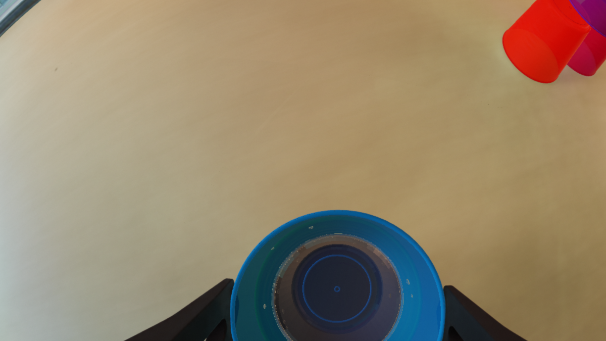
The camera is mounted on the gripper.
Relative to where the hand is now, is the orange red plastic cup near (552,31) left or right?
Right
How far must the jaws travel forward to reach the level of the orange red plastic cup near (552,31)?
7.3 in
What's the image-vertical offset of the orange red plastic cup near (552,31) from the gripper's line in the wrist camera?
Up 4.8 in
